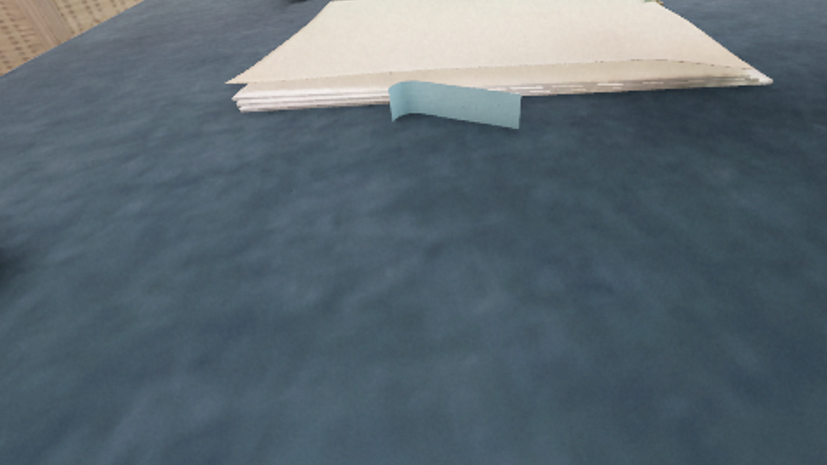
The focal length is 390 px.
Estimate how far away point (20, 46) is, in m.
0.863
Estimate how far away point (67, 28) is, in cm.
89.2
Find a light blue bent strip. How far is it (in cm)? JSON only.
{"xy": [460, 105], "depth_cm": 19.8}
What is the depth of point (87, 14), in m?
0.934
